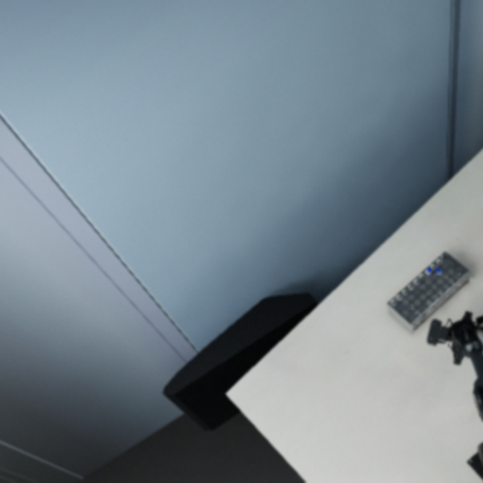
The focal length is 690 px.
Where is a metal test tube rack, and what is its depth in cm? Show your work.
Pixel: (419, 314)
Edge pixels: (397, 320), (460, 262)
Size in pixels = √((460 - 397)² + (320 - 262)²) = 86 px
True size ≈ 28.7 cm
Depth = focal length × true size / size in pixels = 690 × 28.7 / 86 = 230.3 cm
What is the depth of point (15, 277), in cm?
189.5
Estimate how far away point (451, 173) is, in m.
3.238
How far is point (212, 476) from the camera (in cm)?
295.7
